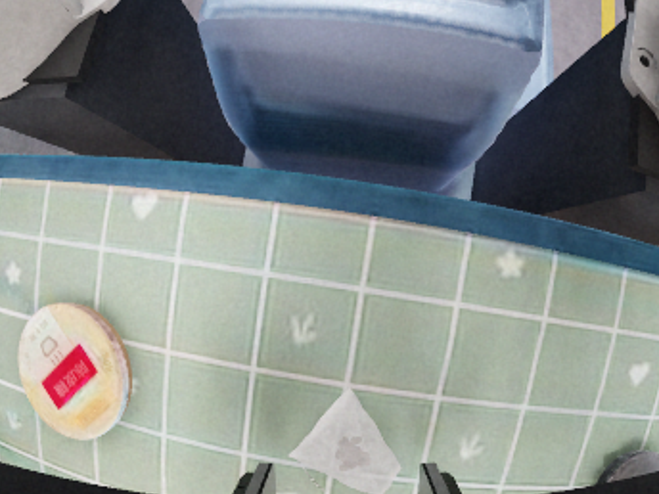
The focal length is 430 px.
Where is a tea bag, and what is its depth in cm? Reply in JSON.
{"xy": [368, 470], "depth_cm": 20.0}
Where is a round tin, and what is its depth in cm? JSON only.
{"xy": [60, 359], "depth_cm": 20.2}
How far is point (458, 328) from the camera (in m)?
0.213
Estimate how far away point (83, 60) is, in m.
0.195
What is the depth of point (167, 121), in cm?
35.7
